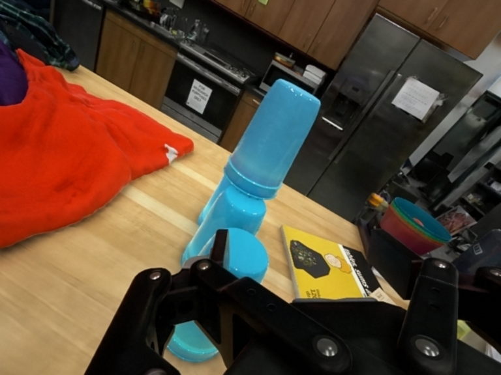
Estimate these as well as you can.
The axial distance from the jaws to point column 42, row 87 is 249 mm.
The green bowl located at column 423, row 231 lies to the gripper's right.
The side-to-side move that centers the gripper on the red orange cloth located at column 47, row 191 is 255 mm left.
The displacement from the fingertips to the light blue cup located at column 276, row 114 in the end-effector frame is 2 mm left, 78 mm up and 103 mm forward.
Taken left-right from the claw, point column 42, row 87 is located 331 mm left.
The distance separating point column 99, row 254 from the fingertips is 227 mm.
Looking down the gripper's axis, the fingertips are behind the red orange cloth located at column 47, row 191 by 124 mm.
The side offset from the fingertips to point column 141, row 127 works out to 239 mm left.
